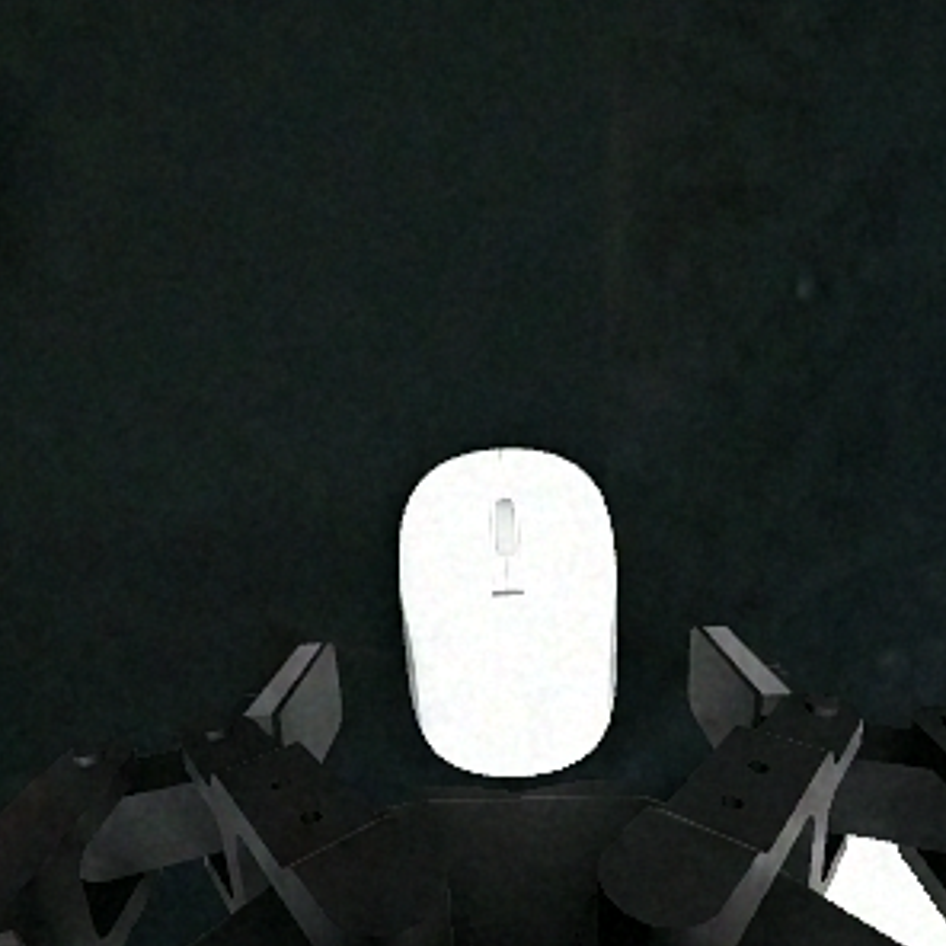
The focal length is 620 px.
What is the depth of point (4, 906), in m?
0.070
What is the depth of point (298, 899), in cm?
6.3
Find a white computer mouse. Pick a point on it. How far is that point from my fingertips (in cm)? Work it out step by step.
Where the fingertips would meet: at (512, 663), depth ≈ 15.5 cm
White computer mouse: at (548, 541), depth ≈ 15.8 cm
Forward = object depth − fingertip depth = 15.8 − 15.5 = 0.3 cm
Right of the fingertips ≈ 0.9 cm
Down from the fingertips ≈ -3.0 cm
Total distance = √(forward² + right² + down²) = √(0.3² + 0.9² + (-3.0)²) = 3.1 cm
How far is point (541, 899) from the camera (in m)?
0.068
